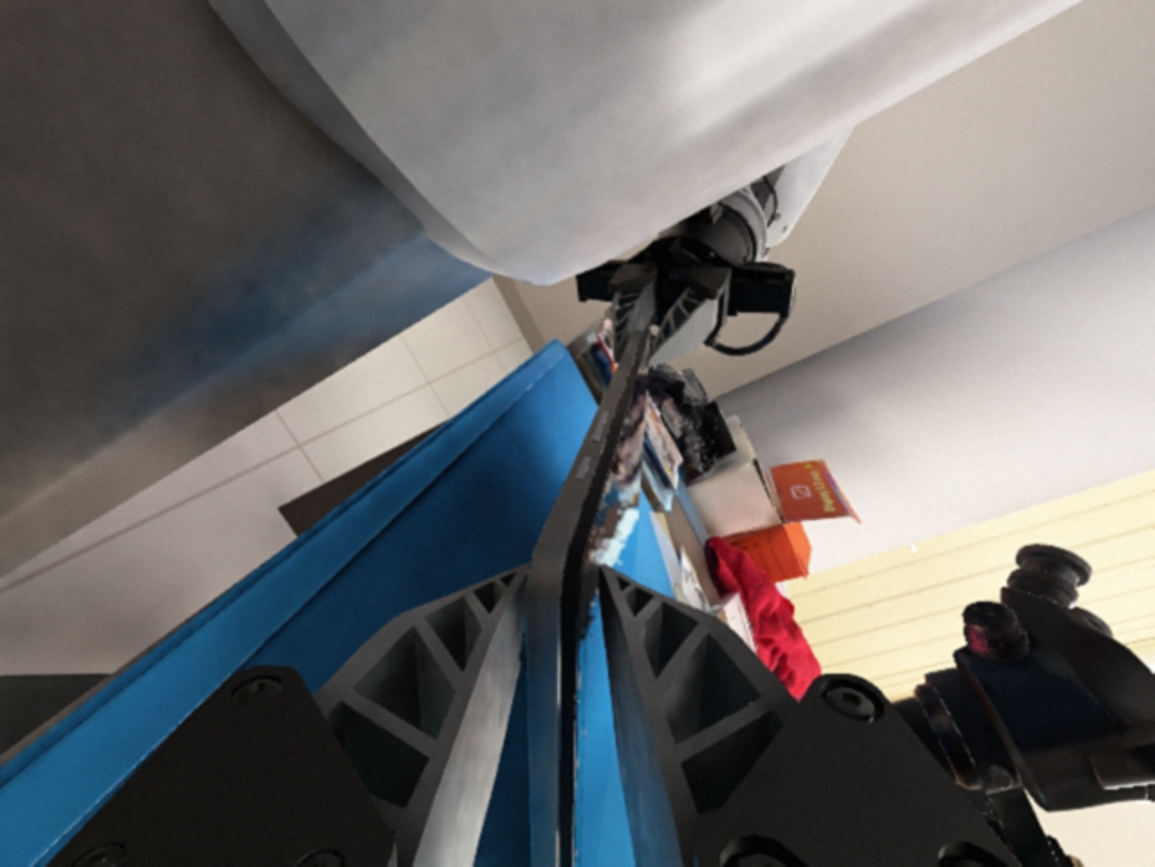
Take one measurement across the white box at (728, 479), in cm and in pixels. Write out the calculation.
Real size: about 9.5 cm
Edges: (689, 495), (755, 469)
Size in pixels = sqrt((755 - 689)^2 + (495 - 469)^2) = 71 px
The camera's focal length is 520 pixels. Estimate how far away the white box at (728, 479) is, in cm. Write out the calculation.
Depth = focal length * real size / size in pixels = 520 * 9.5 / 71 = 69.6 cm
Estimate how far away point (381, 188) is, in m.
0.07
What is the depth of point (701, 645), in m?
0.07
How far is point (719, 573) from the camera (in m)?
0.62
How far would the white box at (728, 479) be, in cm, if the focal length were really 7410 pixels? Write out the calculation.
Depth = focal length * real size / size in pixels = 7410 * 9.5 / 71 = 991.5 cm
